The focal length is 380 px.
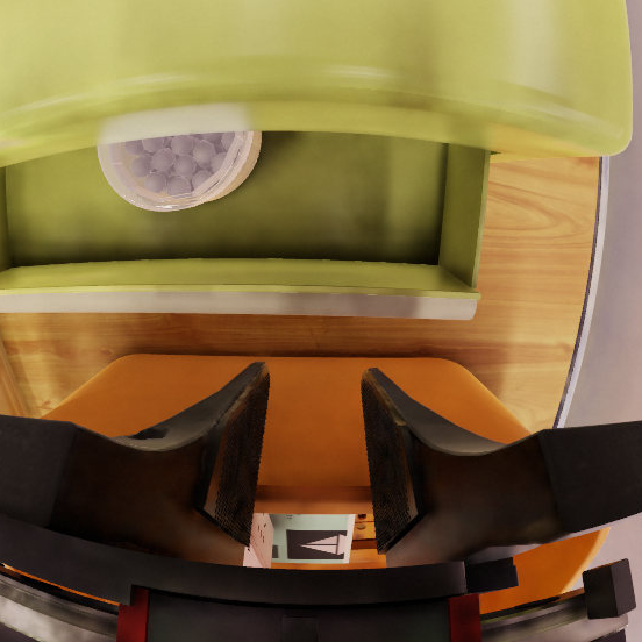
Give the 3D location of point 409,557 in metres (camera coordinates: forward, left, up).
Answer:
(0.080, -0.022, -0.059)

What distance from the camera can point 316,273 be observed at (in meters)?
0.15

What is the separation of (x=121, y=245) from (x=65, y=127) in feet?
0.35

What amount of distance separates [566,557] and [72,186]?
35.8 centimetres

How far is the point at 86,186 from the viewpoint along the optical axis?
0.16 m

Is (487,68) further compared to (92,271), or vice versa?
(92,271)

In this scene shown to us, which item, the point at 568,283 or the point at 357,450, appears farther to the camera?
the point at 568,283

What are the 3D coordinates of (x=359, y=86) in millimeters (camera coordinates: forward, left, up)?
(66, -7, 47)

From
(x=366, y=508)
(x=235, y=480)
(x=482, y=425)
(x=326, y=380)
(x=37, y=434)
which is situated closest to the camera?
(x=37, y=434)

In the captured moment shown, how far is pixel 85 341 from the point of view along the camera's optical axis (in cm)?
28.7

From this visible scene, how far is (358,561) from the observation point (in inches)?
13.65

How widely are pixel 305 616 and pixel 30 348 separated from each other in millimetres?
380

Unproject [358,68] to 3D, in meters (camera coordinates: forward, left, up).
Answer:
(0.063, -0.007, 0.050)

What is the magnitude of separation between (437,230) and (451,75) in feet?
0.37

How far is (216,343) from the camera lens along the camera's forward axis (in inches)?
11.37

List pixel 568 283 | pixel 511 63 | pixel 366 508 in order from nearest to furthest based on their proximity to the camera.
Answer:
pixel 511 63, pixel 366 508, pixel 568 283

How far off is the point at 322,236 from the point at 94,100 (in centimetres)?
12.1

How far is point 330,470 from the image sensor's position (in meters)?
0.15

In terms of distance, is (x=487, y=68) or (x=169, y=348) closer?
(x=487, y=68)

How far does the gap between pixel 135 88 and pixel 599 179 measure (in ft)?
1.27

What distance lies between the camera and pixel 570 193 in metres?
0.25

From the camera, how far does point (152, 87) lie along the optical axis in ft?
0.21

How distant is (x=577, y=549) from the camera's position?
165mm
